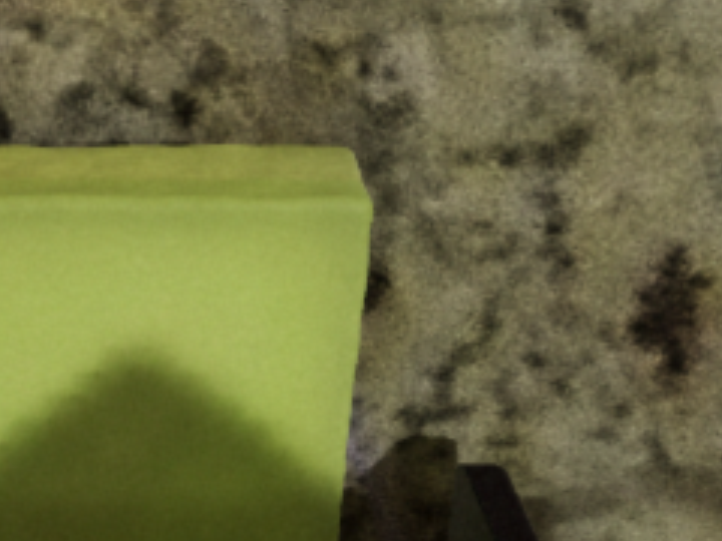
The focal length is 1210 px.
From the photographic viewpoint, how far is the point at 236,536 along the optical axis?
183 millimetres

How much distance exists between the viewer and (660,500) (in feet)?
0.670

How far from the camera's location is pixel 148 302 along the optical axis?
161 mm

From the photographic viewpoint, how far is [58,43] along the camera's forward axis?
177mm

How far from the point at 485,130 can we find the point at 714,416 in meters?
0.058

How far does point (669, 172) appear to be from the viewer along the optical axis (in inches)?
7.23

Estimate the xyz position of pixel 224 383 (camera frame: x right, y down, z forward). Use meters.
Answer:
(-0.019, 0.016, 0.169)

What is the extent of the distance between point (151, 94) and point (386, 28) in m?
0.036

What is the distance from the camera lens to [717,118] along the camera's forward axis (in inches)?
7.11

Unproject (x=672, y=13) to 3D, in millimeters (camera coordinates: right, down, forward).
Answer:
(41, -35, 175)

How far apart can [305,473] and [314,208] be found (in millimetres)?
43

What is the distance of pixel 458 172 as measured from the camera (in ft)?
0.604

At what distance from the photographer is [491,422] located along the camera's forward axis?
20.0 cm

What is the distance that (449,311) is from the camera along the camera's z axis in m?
0.193

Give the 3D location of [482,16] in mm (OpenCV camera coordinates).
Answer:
(16, -36, 175)
